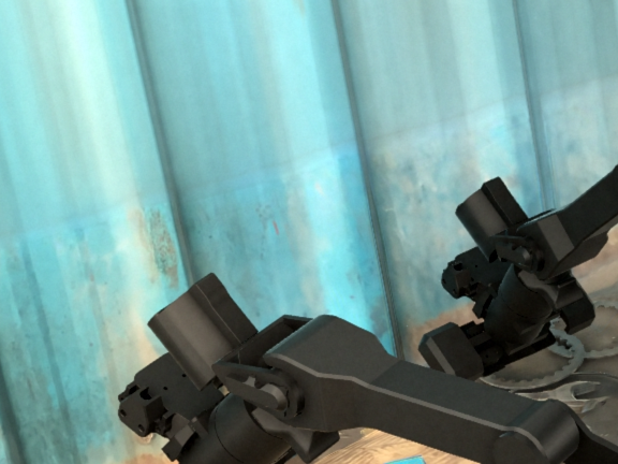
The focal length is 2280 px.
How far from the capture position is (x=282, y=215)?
226.9 centimetres

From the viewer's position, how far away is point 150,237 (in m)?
2.149

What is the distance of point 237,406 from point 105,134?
582 millimetres

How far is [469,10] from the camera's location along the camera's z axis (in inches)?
91.66

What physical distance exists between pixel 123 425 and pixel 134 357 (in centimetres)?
7.0

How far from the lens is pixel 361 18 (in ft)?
7.435

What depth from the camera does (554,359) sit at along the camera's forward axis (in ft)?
7.867

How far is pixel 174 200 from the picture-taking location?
217.1 cm

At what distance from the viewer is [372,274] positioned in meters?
2.320

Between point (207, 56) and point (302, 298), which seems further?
point (302, 298)

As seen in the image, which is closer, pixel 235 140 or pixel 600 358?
pixel 235 140

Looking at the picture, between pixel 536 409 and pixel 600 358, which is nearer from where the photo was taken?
pixel 536 409

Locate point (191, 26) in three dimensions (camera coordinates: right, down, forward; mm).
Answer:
(-111, -193, 2151)

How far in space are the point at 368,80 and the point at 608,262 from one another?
42.6 centimetres

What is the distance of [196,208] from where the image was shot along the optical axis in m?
2.206

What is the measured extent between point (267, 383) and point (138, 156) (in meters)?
0.635

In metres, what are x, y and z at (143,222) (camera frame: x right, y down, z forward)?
(-0.155, -0.009, 2.140)
